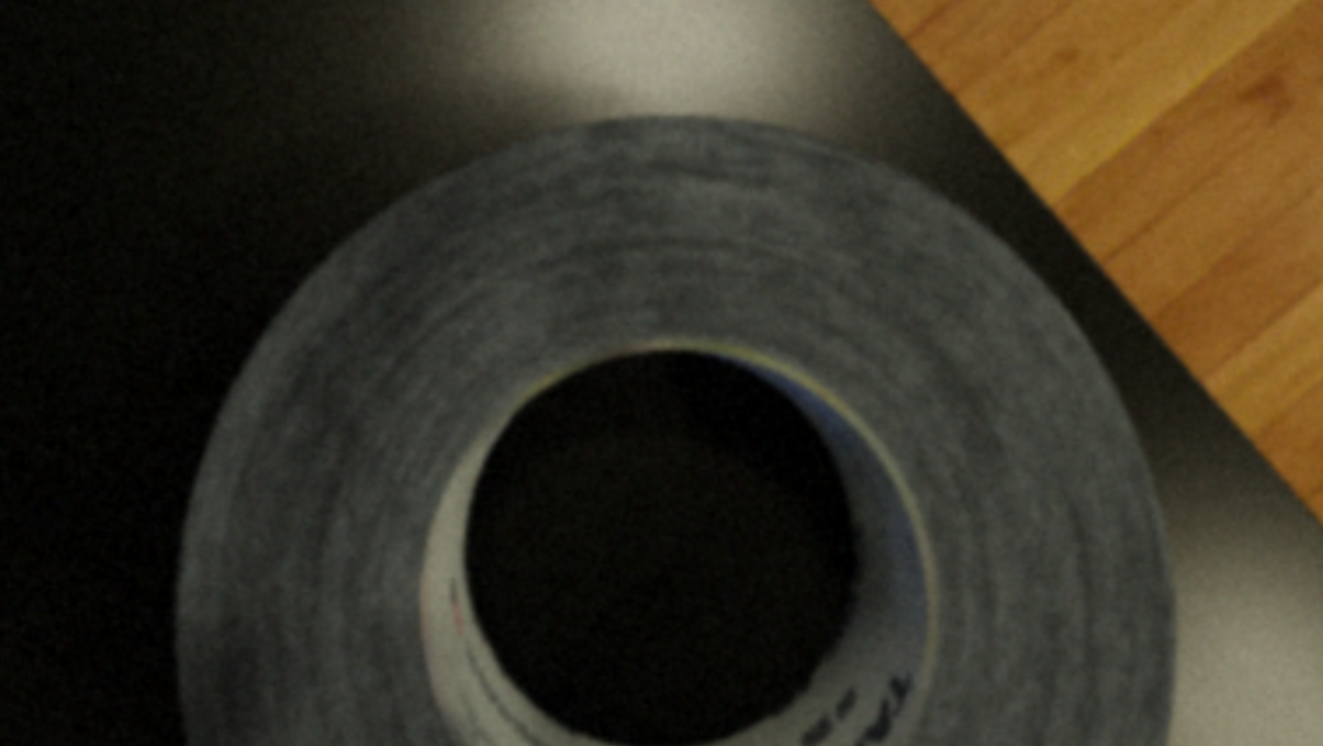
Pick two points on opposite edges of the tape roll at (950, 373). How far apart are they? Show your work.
True size ≈ 15.4 cm
Edge pixels: (175, 633), (1176, 633)
Size in pixels = 1176 - 175 = 1001 px
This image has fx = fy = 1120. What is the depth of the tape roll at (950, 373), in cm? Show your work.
Distance = focal length * true size / size in pixels = 1120 * 15.4 / 1001 = 17.2 cm
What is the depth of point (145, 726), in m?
0.22
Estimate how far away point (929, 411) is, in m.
0.18
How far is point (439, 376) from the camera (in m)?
0.18
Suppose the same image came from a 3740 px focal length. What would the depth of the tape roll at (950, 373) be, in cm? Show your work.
Distance = focal length * true size / size in pixels = 3740 * 15.4 / 1001 = 57.5 cm
